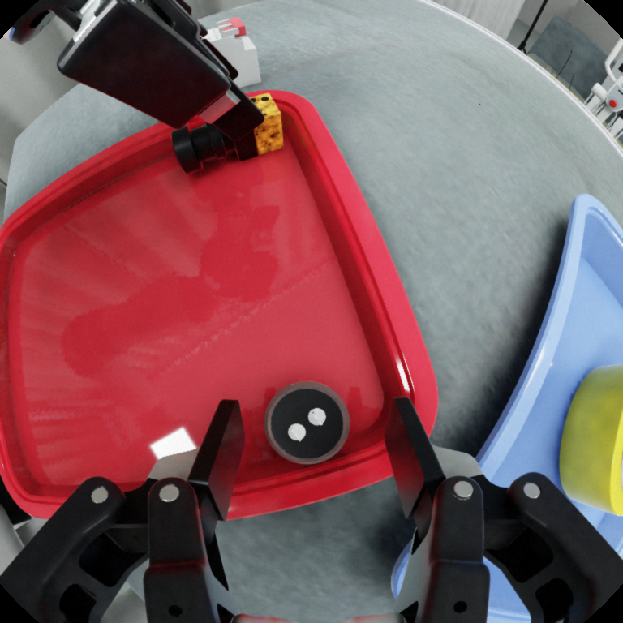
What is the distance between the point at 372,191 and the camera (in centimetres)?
17.2

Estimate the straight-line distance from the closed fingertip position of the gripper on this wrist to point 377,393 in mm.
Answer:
54

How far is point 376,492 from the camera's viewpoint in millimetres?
132

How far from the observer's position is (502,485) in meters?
0.127

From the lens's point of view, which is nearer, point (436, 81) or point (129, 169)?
point (129, 169)

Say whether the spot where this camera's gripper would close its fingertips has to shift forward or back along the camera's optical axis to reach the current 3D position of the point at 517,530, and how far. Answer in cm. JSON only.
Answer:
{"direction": "back", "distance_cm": 5.8}

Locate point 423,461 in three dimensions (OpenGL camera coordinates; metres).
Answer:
(0.029, -0.039, -0.063)

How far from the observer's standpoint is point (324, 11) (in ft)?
0.843

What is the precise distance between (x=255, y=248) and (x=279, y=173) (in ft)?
0.188

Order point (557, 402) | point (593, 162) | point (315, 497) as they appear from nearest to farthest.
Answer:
point (315, 497)
point (557, 402)
point (593, 162)

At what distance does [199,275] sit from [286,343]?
65mm

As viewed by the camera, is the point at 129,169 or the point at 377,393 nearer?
the point at 377,393

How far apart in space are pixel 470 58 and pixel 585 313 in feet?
1.169

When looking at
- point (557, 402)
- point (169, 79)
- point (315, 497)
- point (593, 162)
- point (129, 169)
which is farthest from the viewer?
point (593, 162)

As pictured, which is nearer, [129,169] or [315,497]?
[315,497]

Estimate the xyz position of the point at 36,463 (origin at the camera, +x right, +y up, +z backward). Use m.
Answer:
(-0.213, -0.118, -0.124)

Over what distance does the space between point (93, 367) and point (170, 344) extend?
0.062 metres

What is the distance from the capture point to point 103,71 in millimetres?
44

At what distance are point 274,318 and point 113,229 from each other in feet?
0.450

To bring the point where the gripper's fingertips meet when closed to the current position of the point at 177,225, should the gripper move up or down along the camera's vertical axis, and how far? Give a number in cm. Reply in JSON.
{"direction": "up", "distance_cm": 9.3}

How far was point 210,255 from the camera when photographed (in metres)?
0.159

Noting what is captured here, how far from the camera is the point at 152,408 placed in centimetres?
13.9

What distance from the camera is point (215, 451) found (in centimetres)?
6.8

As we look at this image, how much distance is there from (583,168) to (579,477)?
1.067 feet

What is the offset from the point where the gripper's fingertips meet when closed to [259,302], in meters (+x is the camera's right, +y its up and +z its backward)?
(-0.029, 0.043, -0.052)

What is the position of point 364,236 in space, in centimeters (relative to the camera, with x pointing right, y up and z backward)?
(2.6, 3.7, -13.7)

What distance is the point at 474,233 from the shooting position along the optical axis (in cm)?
16.7
